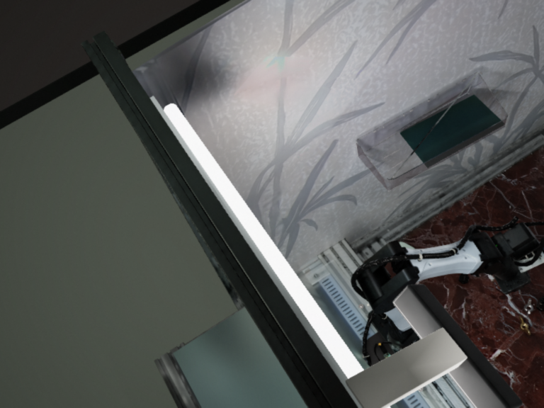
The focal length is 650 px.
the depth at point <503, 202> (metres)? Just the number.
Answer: 1.77
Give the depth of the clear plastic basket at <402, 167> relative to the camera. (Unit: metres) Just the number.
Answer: 1.49
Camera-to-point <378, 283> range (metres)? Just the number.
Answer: 1.28
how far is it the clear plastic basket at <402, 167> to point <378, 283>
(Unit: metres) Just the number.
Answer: 0.33
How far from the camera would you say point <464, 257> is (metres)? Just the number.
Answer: 1.32
